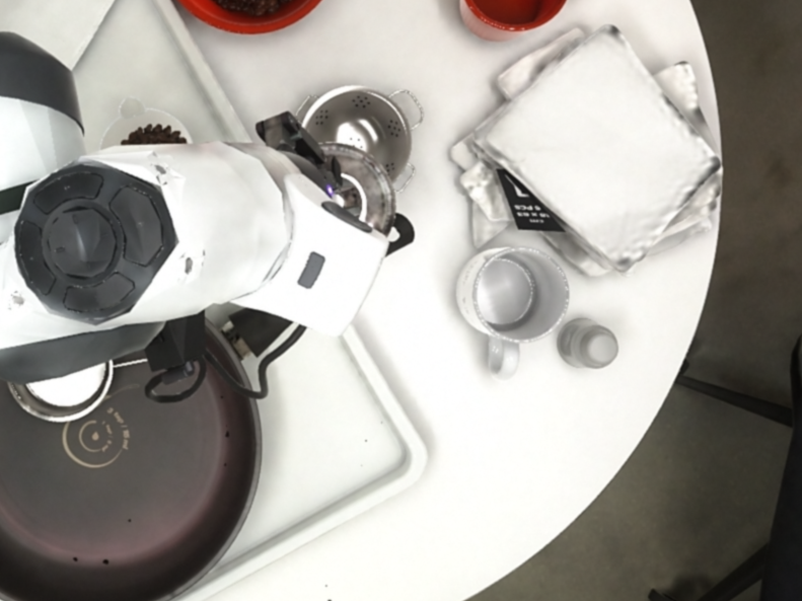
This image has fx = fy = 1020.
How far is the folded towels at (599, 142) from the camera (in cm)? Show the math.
Actual span ≈ 17.0 cm
Endpoints: (537, 76), (672, 218)
Span in the image = √((672 − 537)² + (218 − 76)²) = 196 px
Depth = focal length × actual span ÷ span in the image = 1020 × 17.0 ÷ 196 = 88.5 cm
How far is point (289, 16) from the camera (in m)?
0.904
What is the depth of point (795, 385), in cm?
122.4
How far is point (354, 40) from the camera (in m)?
0.960
